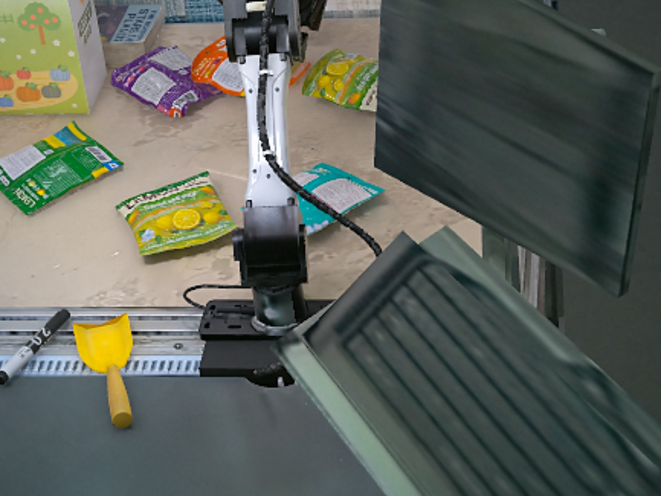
Question: Can you tell if the yellow scoop located at (103, 353) is closer to the camera than the purple snack bag located at (157, 74)?
Answer: Yes.

Question: Let me know the depth of the surface at (277, 333). Give it in m. Reply in plain English.
Answer: The surface at (277, 333) lies at roughly 2.38 meters from the camera.

Question: I'm wondering how far the purple snack bag located at (157, 74) is from the green snack bag located at (69, 167). Give it in m. Reply in plain English.
Answer: The green snack bag located at (69, 167) and the purple snack bag located at (157, 74) are 0.24 meters apart.

Question: At what distance from the camera does the green snack bag located at (69, 167) appear in m? Reply in plain English.
Answer: The estimated depth of the green snack bag located at (69, 167) from the camera is 2.72 meters.

Question: how much behind the surface at (176, 219) is the surface at (98, 19)
Give it in m. Reply in plain English.
Answer: The range offset of the surface at (98, 19) beyond the surface at (176, 219) is 0.45 meters.

Question: Let me know the depth of the surface at (60, 432). Give it in m. Reply in plain English.
Answer: The distance between the lens and the surface at (60, 432) is 2.32 meters.

Question: how far away is the surface at (89, 104) from the yellow scoop located at (103, 353)
Give it in m. Reply in plain English.
Answer: The surface at (89, 104) lies at a distance from the yellow scoop located at (103, 353) of about 0.57 meters.

Question: Please determine how far apart the surface at (307, 80) and the surface at (60, 432) are. Give it in m. Reply in plain English.
Answer: The distance of the surface at (307, 80) from the surface at (60, 432) is about 0.74 meters.

